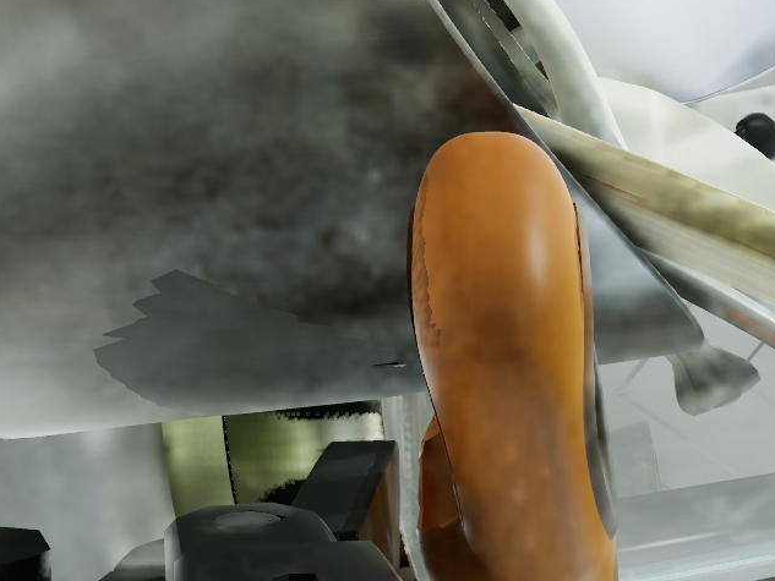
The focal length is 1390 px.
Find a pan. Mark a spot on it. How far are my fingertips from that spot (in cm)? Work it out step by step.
Where the fingertips would meet: pixel (587, 542), depth ≈ 14.4 cm
Pan: pixel (485, 217), depth ≈ 11.4 cm
Forward = object depth - fingertip depth = 11.4 - 14.4 = -3.0 cm
Right of the fingertips ≈ -1.1 cm
Down from the fingertips ≈ -3.4 cm
Total distance = sqrt(forward^2 + right^2 + down^2) = sqrt((-3.0)^2 + (-1.1)^2 + (-3.4)^2) = 4.7 cm
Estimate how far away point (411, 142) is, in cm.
14.2
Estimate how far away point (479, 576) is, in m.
0.135
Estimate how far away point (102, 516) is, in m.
0.366
